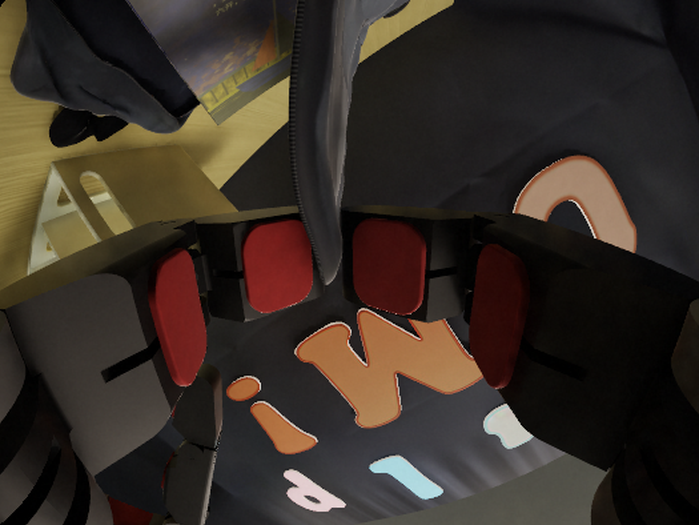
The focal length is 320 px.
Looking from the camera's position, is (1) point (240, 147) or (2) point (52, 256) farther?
(1) point (240, 147)

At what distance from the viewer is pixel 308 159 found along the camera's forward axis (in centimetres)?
8.4

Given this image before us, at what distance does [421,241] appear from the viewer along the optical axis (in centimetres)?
10.2

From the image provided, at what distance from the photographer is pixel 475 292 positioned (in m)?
0.08

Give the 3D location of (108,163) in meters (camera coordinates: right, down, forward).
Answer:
(-0.249, -0.106, 0.252)

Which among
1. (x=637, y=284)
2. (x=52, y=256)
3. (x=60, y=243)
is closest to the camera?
(x=637, y=284)

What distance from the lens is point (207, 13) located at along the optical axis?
0.14 m

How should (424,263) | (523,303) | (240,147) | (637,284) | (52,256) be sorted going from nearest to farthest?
(637,284), (523,303), (424,263), (52,256), (240,147)

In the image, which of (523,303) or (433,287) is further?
(433,287)

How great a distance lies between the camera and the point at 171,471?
17.8 cm

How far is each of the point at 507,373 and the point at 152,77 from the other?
335mm

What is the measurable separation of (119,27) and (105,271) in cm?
22.6

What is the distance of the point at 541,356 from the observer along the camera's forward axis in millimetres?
57

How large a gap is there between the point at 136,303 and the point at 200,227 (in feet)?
0.19

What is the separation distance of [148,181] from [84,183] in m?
0.08

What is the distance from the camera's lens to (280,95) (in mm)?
484

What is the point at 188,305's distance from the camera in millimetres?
79

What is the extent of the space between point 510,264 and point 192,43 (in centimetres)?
21.6

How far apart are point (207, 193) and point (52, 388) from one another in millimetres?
368

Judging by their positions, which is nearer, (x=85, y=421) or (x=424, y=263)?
(x=85, y=421)

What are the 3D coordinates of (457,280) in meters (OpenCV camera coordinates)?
(0.039, 0.006, 0.111)

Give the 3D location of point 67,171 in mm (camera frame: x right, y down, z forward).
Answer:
(-258, -88, 202)

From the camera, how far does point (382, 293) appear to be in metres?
0.12
